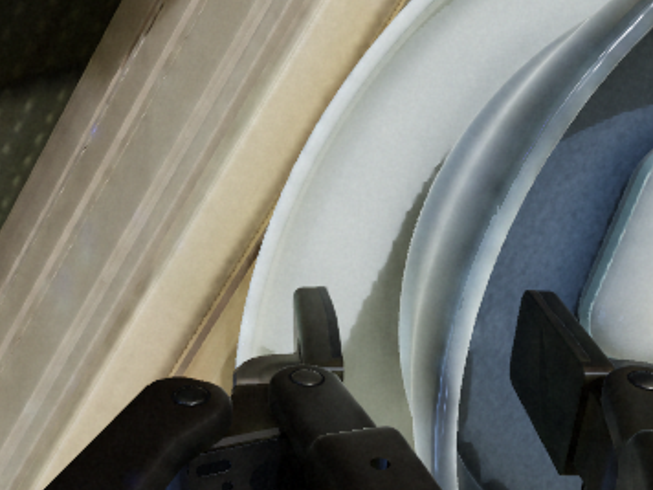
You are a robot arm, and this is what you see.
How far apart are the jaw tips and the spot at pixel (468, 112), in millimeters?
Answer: 60 mm.
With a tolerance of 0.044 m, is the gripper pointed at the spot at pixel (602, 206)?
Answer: Nope.
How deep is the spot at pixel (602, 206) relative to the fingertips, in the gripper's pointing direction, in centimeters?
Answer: 4.1 cm.
